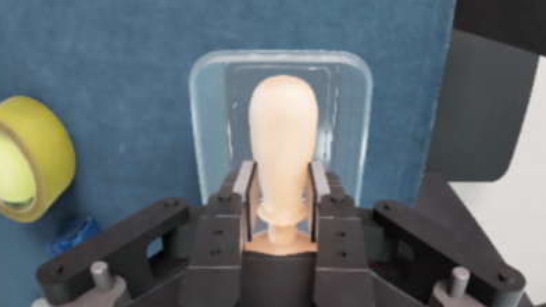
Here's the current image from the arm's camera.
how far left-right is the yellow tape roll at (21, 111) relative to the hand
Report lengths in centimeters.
21.7 centimeters left

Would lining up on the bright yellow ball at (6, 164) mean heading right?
No

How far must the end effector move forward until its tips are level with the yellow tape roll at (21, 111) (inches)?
2.9 inches

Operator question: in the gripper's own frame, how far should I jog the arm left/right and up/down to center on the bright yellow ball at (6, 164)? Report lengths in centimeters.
22.2 centimeters left, 1.0 centimeters down

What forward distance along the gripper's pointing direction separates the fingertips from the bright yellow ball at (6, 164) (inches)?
1.8 inches

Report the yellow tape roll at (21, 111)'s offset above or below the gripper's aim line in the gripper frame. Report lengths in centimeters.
2.6 centimeters up

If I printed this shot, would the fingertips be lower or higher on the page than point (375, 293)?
Higher

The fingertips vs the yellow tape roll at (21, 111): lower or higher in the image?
Lower

